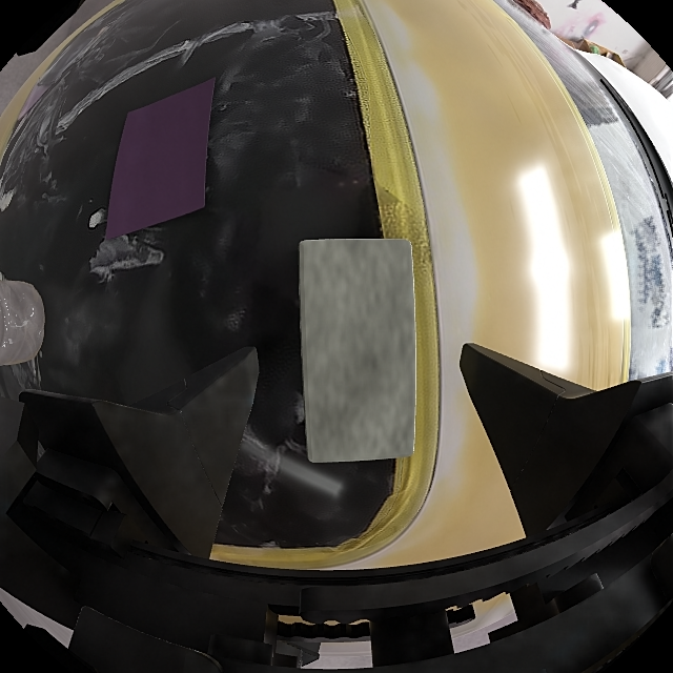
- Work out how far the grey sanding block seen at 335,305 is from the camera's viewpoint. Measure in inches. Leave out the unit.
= 5.0
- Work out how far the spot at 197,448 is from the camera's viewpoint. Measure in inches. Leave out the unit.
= 2.4
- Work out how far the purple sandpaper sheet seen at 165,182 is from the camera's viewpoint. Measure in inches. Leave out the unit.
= 5.4
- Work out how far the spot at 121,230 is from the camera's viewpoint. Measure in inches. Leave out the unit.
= 5.5
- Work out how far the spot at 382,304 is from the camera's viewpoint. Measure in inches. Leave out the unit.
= 5.0
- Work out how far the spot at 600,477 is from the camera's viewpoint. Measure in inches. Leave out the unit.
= 1.7
